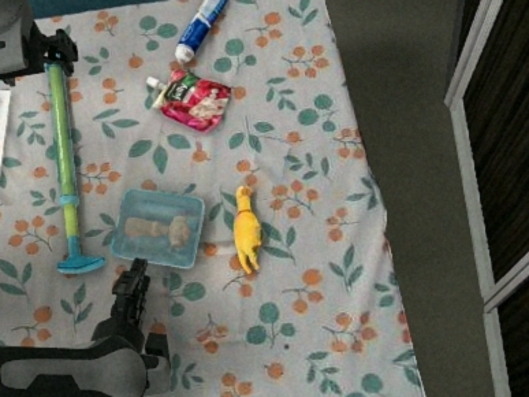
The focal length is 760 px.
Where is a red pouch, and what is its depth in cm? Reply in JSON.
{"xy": [196, 93], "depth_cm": 131.9}
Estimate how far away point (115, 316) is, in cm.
108.8
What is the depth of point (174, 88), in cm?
132.9
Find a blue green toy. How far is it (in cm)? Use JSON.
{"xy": [55, 103], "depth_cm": 131.0}
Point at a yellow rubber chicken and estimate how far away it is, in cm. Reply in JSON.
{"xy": [248, 221], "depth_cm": 123.2}
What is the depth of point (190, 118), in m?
1.313
